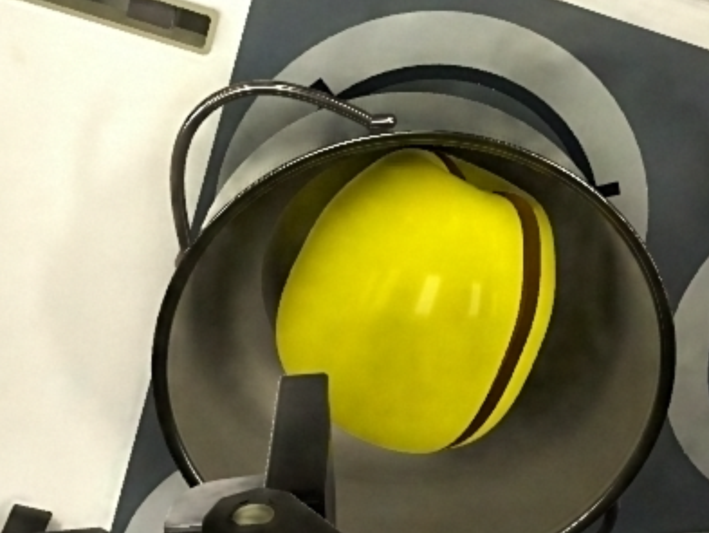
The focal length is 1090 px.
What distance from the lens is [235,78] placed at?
0.909 ft

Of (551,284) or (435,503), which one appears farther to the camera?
(435,503)

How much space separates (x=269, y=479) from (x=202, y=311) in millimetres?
168

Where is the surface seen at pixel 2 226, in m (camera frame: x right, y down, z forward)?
(-0.094, -0.011, 0.293)

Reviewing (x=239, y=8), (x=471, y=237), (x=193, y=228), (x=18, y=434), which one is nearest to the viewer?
(x=471, y=237)

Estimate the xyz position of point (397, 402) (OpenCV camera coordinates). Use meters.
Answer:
(0.010, 0.030, 0.240)

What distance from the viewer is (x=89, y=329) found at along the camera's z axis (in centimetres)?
30.6

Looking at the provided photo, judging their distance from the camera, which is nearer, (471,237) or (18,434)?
(471,237)

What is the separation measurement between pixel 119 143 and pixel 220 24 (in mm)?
41

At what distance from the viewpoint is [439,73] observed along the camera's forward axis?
10.91 inches

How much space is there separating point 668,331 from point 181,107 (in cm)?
13.3

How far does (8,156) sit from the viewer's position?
0.936ft

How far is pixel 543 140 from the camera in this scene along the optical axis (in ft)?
0.864

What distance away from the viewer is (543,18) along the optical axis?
10.70 inches

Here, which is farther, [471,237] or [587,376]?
[587,376]

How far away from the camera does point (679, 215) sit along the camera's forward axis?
29.4 centimetres

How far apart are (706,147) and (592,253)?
41 mm

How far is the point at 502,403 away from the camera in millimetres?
252

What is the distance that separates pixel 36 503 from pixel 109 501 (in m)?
0.021

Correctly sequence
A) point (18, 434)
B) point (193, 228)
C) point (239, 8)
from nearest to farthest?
1. point (239, 8)
2. point (193, 228)
3. point (18, 434)

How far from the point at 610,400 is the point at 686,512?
3.04 inches

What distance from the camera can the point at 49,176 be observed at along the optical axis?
28.7cm

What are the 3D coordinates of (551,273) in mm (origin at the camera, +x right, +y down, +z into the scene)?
(46, 2, 251)
